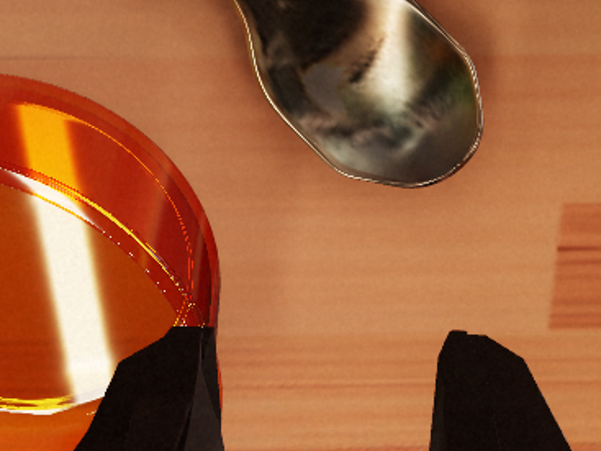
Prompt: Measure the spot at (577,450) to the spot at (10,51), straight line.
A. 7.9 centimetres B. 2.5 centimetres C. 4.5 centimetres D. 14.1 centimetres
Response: D

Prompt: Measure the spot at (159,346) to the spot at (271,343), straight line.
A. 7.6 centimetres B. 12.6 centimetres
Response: A

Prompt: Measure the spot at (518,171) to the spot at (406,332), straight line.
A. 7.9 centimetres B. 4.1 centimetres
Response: B

